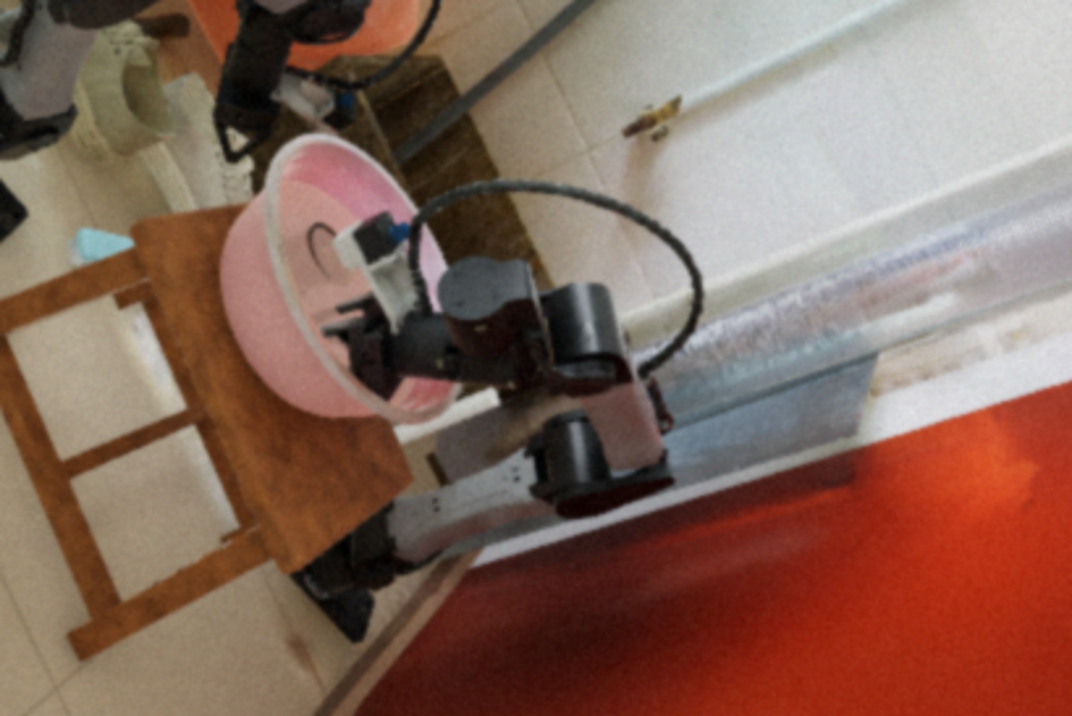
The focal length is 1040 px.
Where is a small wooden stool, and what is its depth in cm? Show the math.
Pixel: (250, 428)
Edge pixels: (110, 256), (247, 571)
Size in pixels = √((247 - 110)² + (571 - 256)²) = 344 px
True size ≈ 28.4 cm
Distance = focal length × true size / size in pixels = 1040 × 28.4 / 344 = 85.9 cm
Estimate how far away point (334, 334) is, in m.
0.858
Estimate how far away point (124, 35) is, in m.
1.161
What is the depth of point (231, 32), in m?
1.378
